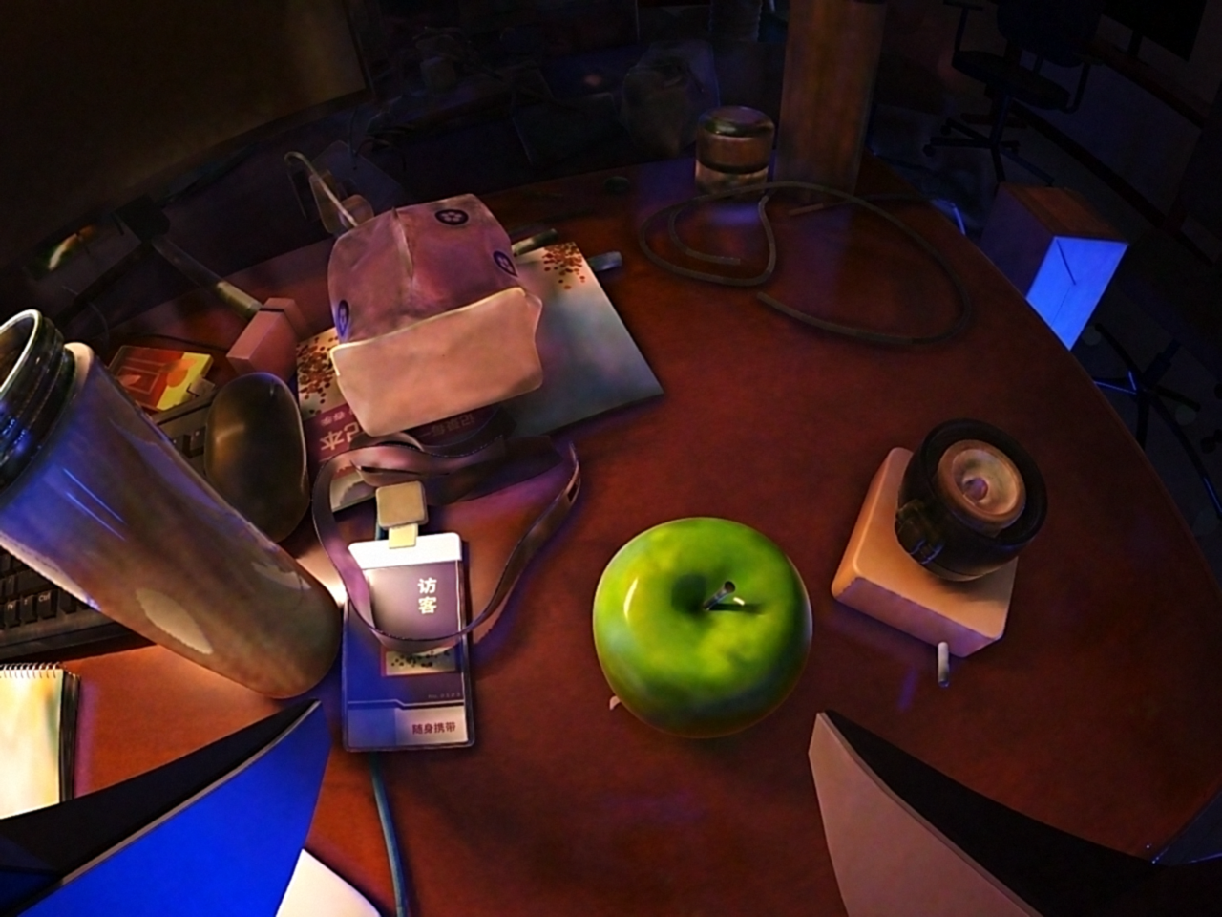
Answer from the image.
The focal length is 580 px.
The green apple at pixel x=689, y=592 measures seven centimetres across.
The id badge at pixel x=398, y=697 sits twenty-three centimetres from the camera.
